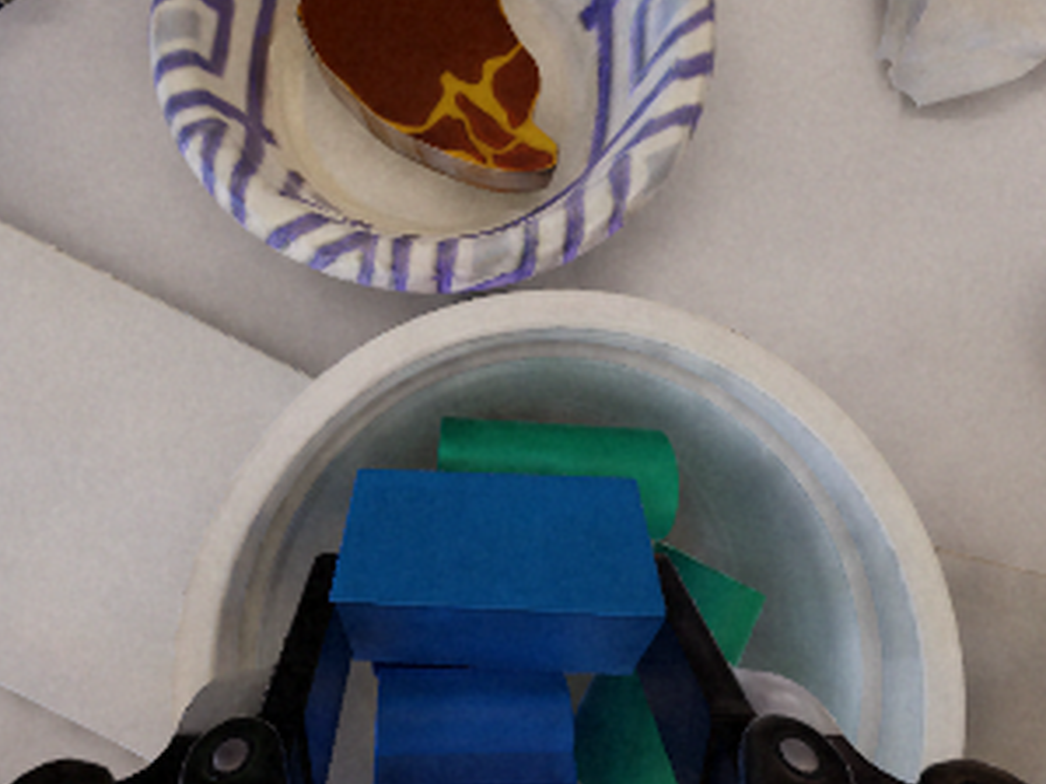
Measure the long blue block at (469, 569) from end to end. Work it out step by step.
Real size ≈ 5.8 cm
Edge pixels: (335, 565), (657, 577)
Apparent size = √((657 - 335)² + (577 - 565)²) = 322 px
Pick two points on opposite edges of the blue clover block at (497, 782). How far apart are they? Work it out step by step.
Real size ≈ 3.8 cm
Edge pixels: (375, 782), (577, 782)
Apparent size = 577 - 375 = 202 px
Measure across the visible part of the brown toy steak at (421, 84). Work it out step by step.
Real size ≈ 5.6 cm
Edge pixels: (349, 109), (527, 49)
Apparent size = √((527 - 349)² + (109 - 49)²) = 188 px
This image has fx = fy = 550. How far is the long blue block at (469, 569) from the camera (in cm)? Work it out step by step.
Depth = focal length × real size / apparent size = 550 × 5.8 / 322 = 9.9 cm
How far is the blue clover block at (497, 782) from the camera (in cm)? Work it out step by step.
Depth = focal length × real size / apparent size = 550 × 3.8 / 202 = 10.3 cm
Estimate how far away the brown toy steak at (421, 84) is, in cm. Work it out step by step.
Depth = focal length × real size / apparent size = 550 × 5.6 / 188 = 16.4 cm
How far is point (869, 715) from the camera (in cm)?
11.6
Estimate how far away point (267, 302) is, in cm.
17.6
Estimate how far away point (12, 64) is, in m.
0.18
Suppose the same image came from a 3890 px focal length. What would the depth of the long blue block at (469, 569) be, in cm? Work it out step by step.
Depth = focal length × real size / apparent size = 3890 × 5.8 / 322 = 70.1 cm
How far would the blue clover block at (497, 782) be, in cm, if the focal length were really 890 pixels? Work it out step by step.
Depth = focal length × real size / apparent size = 890 × 3.8 / 202 = 16.7 cm
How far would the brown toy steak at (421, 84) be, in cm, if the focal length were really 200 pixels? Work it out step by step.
Depth = focal length × real size / apparent size = 200 × 5.6 / 188 = 6.0 cm
